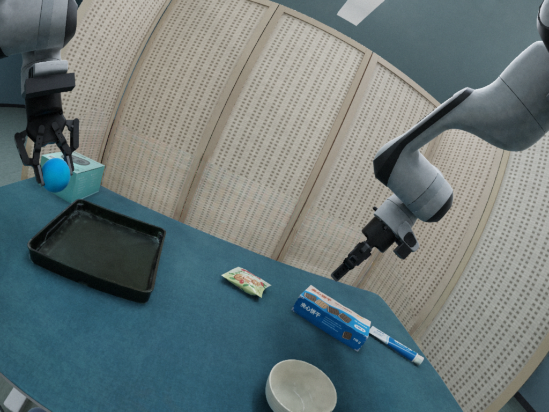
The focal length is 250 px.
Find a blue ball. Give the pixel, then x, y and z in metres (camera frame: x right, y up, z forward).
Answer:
[61,176], at (-0.368, 0.051, 0.310)

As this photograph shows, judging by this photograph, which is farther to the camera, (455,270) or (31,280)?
(455,270)

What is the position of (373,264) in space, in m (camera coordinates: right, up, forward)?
(0.535, -0.313, 1.222)

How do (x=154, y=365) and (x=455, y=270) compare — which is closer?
(x=154, y=365)

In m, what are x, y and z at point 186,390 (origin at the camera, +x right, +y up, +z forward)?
(-0.129, -0.269, 0.271)

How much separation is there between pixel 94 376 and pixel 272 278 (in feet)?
1.889

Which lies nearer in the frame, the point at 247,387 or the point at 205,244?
the point at 247,387

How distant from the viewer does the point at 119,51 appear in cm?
73.9

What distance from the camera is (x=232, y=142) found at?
1005 millimetres

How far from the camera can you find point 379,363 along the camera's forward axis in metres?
0.501

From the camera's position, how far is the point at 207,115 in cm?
96.9

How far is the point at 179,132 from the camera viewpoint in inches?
38.64

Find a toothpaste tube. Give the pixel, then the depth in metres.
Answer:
(404, 352), 0.551 metres

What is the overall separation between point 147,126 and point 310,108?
734 millimetres

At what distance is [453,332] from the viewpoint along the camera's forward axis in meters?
0.622

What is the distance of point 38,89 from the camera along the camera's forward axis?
0.710 feet

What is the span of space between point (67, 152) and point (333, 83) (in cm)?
100.3

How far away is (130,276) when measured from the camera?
17.32 inches

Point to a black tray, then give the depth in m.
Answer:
(97, 232), 0.503 m

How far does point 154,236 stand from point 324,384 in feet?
1.829

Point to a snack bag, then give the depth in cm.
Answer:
(258, 287), 59.6 cm
